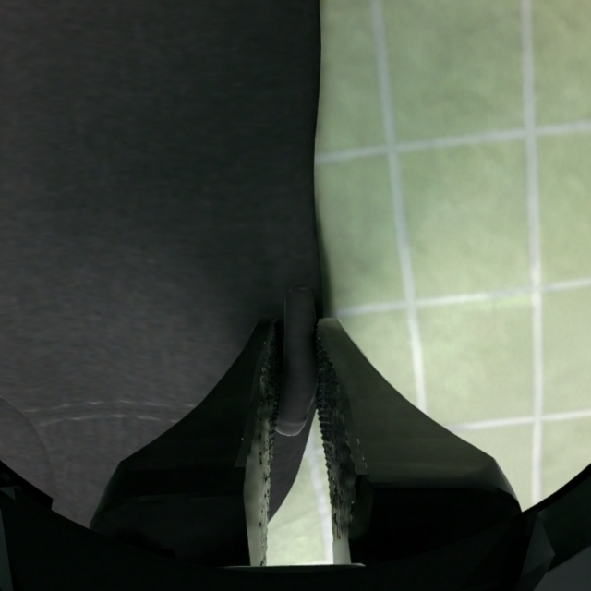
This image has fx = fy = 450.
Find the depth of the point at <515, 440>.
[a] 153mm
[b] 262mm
a

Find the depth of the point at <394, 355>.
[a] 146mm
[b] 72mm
a

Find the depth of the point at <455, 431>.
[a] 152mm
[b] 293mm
a

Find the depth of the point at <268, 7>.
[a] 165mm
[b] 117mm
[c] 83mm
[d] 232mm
b

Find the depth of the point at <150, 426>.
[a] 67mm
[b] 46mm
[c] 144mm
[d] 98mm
c

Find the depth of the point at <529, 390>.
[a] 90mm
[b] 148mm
b

